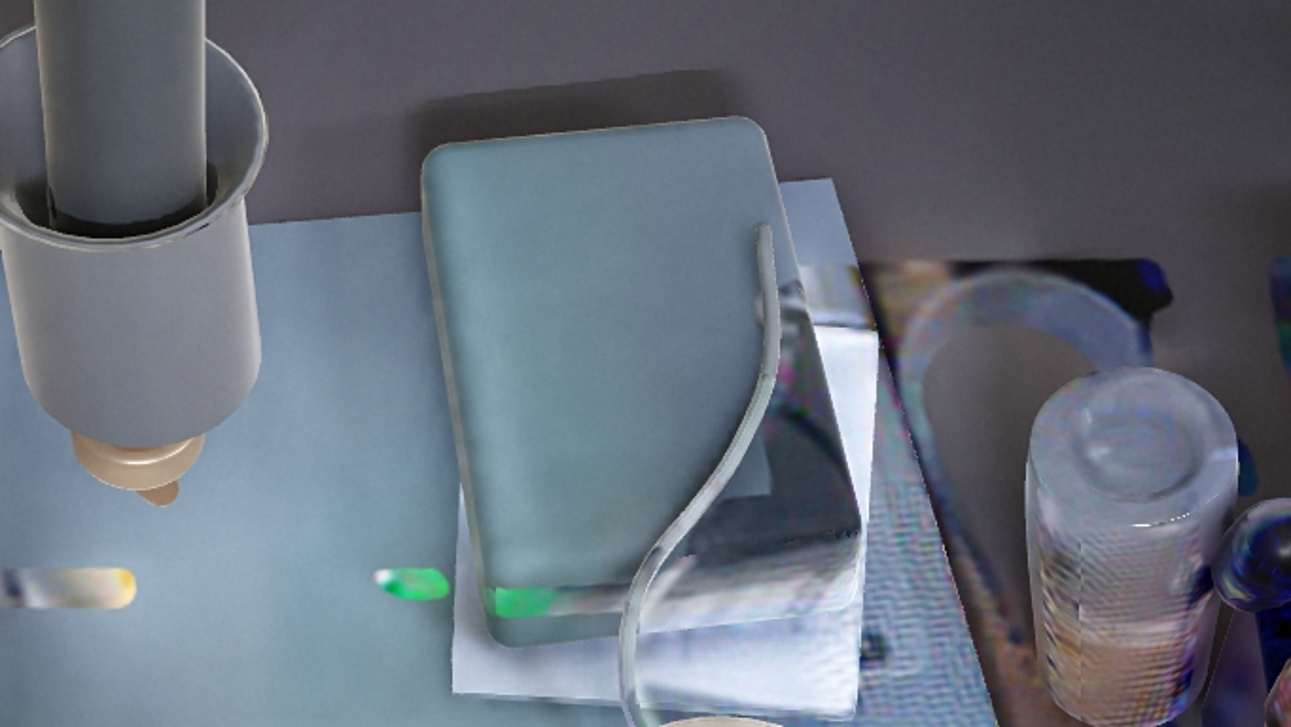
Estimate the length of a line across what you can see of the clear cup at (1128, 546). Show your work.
True size: about 4.5 cm
Endpoints: (1028, 546), (1217, 546)
Size in the image = 1217 - 1028 = 189 px
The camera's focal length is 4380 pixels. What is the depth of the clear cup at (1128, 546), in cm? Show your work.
Depth = focal length * true size / size in the image = 4380 * 4.5 / 189 = 104.3 cm
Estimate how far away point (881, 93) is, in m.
1.195
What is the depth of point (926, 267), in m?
1.158
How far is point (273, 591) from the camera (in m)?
1.069
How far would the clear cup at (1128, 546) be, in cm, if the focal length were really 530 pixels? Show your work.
Depth = focal length * true size / size in the image = 530 * 4.5 / 189 = 12.6 cm
